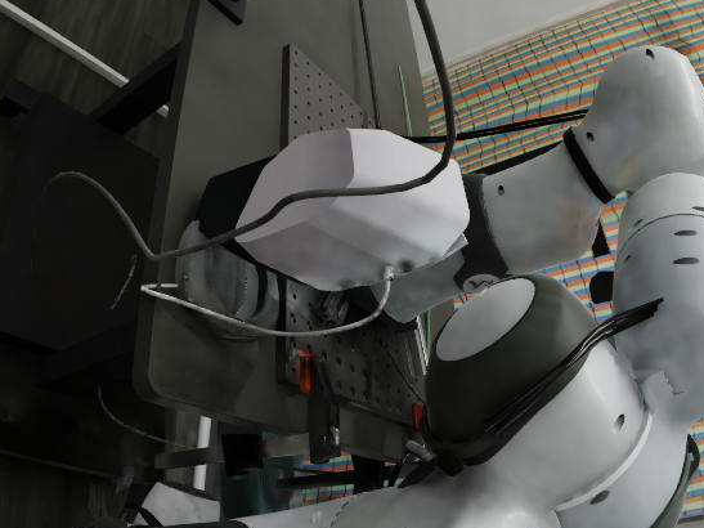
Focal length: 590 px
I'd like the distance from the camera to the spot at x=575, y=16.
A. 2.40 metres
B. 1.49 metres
B
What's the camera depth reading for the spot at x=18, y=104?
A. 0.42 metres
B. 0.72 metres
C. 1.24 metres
C
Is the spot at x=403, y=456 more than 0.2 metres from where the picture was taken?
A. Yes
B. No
A
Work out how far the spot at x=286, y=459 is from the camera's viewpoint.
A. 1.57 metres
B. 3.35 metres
A
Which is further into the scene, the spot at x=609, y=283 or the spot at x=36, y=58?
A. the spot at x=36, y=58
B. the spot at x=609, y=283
A
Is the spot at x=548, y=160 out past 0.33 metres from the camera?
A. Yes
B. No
A
